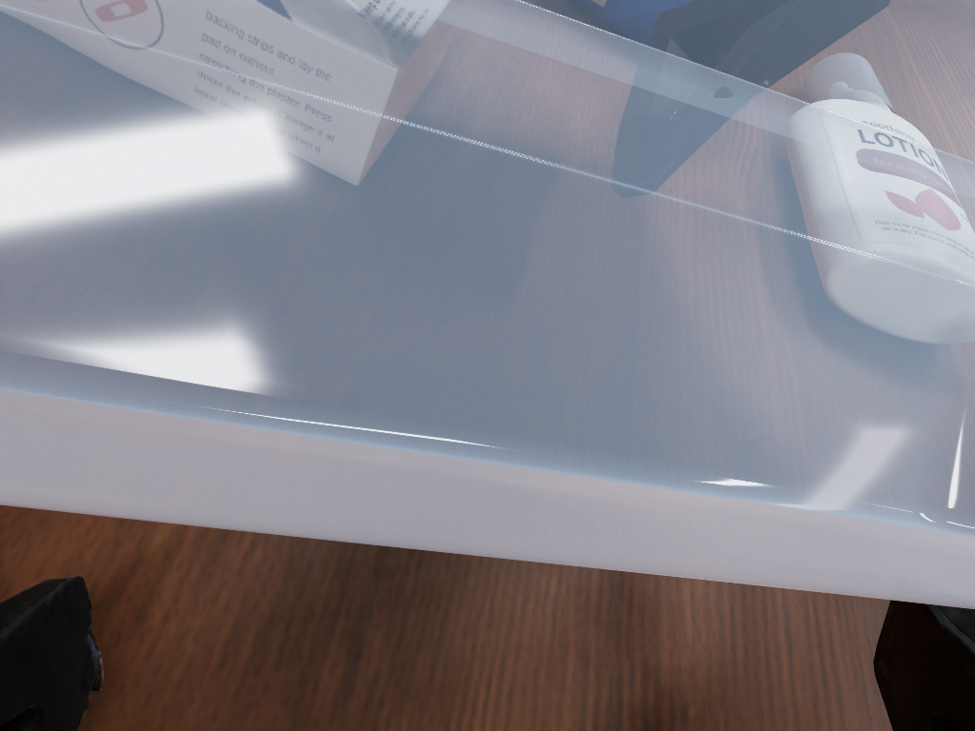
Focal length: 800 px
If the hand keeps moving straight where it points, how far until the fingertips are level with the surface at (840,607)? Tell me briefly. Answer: Close to 2.4 in.
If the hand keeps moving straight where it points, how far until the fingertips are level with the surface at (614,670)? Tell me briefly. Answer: Close to 1.3 in.
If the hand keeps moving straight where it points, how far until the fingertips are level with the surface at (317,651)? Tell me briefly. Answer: Close to 0.8 in.
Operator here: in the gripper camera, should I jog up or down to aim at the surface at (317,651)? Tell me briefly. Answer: Camera frame says down.
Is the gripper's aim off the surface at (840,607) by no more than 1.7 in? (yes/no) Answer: No.
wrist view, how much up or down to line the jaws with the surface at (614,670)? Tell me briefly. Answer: Shift 1.8 in down to line up.
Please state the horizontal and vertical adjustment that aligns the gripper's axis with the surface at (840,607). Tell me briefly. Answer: The gripper should go 3.2 in right and 2.3 in down.
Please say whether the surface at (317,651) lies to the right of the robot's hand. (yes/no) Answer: No.
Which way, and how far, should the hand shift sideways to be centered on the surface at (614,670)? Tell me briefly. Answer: 1.0 in right, more or less.
